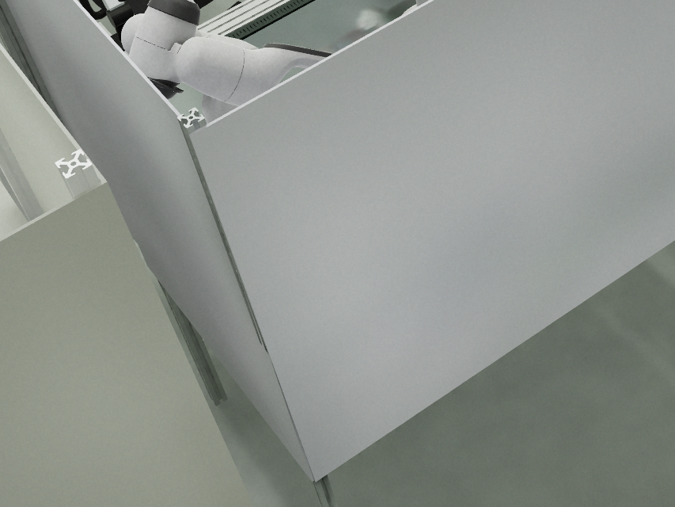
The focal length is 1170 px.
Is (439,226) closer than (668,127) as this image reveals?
Yes

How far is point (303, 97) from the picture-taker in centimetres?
171.0

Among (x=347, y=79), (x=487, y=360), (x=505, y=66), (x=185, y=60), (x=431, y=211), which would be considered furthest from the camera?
(x=487, y=360)

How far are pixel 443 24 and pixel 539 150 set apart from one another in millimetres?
427

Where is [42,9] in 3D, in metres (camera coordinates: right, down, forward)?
(-0.550, -0.455, 2.195)

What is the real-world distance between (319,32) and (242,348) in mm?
1212

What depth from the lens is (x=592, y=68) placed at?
206.2cm

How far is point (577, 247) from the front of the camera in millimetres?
2406

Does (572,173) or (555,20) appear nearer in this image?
(555,20)

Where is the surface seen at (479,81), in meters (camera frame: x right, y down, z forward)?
(0.233, -0.281, 1.911)

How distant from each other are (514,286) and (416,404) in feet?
1.047

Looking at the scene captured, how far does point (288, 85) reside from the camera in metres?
1.679

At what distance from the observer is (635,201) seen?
7.963 ft

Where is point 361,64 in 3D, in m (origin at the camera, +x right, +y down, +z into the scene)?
(0.035, -0.279, 1.735)

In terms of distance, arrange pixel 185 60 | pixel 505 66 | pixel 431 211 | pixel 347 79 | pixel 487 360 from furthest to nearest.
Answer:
1. pixel 487 360
2. pixel 185 60
3. pixel 431 211
4. pixel 505 66
5. pixel 347 79

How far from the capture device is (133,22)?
7.710 feet

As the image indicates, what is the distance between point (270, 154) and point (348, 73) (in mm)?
167

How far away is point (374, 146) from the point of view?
6.115ft

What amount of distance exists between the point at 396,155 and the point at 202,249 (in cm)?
39.7

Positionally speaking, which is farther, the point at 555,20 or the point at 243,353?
the point at 243,353

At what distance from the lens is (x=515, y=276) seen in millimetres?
2339

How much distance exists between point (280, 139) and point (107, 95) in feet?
1.592

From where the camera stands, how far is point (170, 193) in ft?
6.721
